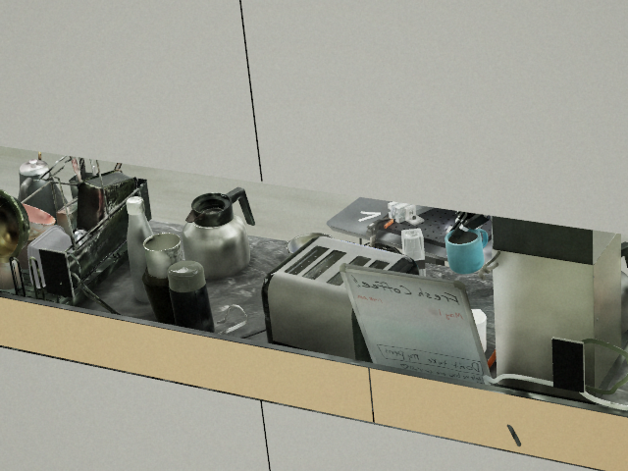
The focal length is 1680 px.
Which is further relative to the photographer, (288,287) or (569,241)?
(288,287)

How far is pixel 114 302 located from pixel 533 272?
1.143 meters

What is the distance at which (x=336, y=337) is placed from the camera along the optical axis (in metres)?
3.645

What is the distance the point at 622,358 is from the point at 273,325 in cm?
76.8

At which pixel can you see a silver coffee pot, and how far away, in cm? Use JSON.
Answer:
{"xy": [227, 250], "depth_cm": 407.0}

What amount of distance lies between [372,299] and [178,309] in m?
0.561

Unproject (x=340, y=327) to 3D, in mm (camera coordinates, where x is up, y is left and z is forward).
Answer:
(-198, -56, 3624)

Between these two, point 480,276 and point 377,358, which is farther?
point 377,358

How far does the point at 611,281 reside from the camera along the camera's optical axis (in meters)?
3.433

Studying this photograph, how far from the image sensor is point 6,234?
404.5 cm

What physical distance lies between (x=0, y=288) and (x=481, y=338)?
118.8cm

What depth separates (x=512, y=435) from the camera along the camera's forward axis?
3.383m

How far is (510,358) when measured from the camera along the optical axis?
349.8 cm

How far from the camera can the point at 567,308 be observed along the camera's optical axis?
3.377 metres

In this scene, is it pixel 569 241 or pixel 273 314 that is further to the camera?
pixel 273 314

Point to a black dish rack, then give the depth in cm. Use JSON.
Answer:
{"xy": [92, 252], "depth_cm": 405.2}

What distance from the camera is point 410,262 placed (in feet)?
12.188

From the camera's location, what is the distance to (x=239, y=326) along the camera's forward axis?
12.526ft

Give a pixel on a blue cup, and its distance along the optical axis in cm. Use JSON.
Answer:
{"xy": [458, 250], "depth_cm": 389.2}

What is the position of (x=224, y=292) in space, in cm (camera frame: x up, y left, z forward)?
(-13.8, 21.6, 403.8)
